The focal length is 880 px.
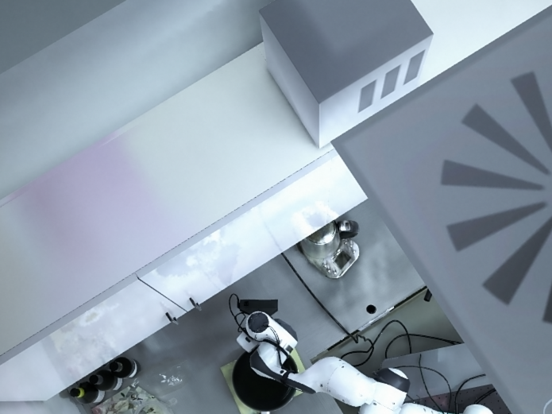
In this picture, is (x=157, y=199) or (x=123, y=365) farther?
(x=123, y=365)

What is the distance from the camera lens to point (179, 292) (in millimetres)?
2448

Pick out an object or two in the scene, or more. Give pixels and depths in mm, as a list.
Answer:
- cabinet door (60, 354): 2270 mm
- wine bottle (99, 381): 3002 mm

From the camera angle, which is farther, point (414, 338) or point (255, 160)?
point (414, 338)

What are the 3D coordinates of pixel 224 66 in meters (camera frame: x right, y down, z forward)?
(-0.124, -0.338, 2.126)

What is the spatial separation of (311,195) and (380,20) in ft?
2.121

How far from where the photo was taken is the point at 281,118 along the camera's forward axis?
2094 millimetres

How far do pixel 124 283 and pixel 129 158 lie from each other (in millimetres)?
295

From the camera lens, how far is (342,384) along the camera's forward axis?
264.3cm

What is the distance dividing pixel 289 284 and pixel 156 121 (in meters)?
1.342

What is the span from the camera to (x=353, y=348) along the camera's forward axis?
4151mm

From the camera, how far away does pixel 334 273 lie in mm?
3282

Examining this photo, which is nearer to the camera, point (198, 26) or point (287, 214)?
point (198, 26)

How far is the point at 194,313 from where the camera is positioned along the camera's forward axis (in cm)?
329.9

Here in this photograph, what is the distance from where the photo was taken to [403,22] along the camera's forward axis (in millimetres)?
1777

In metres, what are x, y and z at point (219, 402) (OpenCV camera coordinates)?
(-0.206, 0.712, 3.227)

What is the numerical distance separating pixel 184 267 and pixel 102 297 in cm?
25.2

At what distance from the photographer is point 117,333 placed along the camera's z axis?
2458mm
